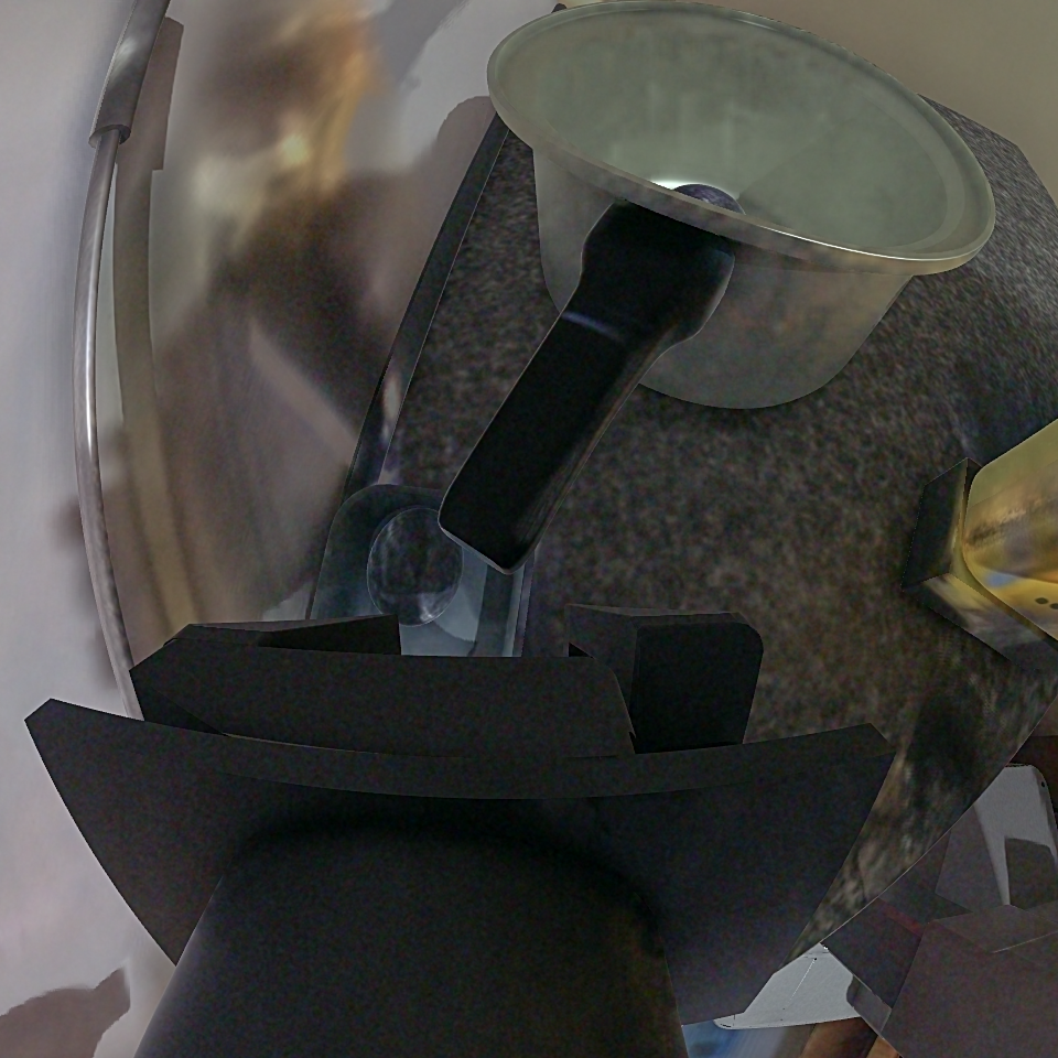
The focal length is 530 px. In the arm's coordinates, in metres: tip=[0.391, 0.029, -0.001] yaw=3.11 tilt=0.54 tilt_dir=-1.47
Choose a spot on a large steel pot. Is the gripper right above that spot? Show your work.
Large steel pot: pixel (881, 207)
Going straight down, the gripper lands at: (510, 647)
Error right in the picture ≈ 0.233 m
Error up in the picture ≈ 0.240 m
Picture right, in the arm's axes = (cos(yaw), sin(yaw)) = (cos(3.11), sin(3.11)) = (-1.000, 0.032)
Picture up, in the arm's axes = (-sin(yaw), cos(yaw)) = (-0.032, -1.000)
Move = error right × picture right + error up × picture up = 0.233 × (-1.000, 0.032) + 0.240 × (-0.032, -1.000) = (-0.241, -0.233) m
Goal = tip + move = (0.391, 0.029) + (-0.241, -0.233) = (0.150, -0.204) m
Length of the move = √((-0.241)² + (-0.233)²) = 0.335 m
Lined up (within 0.02 m)? 0.335 ≥ 0.02, so no
